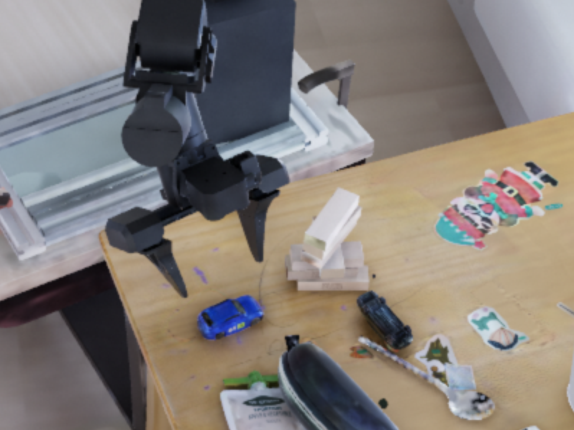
Question: From where this photo was taken, how far away is the spot at pixel (271, 22)? A rough figure will do.
Answer: 1.9 m

Question: From where this photo was taken, how far away is the black toy car at pixel (369, 305)? A rough figure will do.
Answer: 1.5 m

Question: From where this photo was taken, how far away is the wooden block at pixel (307, 284)? A rough figure will do.
Answer: 1.5 m

Question: From where this photo was taken, how far away is the spoon at pixel (479, 409)? A rough figure will do.
Answer: 1.4 m

Question: From where this photo was taken, how far away is the black glasses case at pixel (320, 389)? A rough figure will do.
Answer: 1.4 m

Question: From where this photo was taken, how far away is the spot at pixel (179, 407)? A rough figure will do.
Answer: 1.4 m

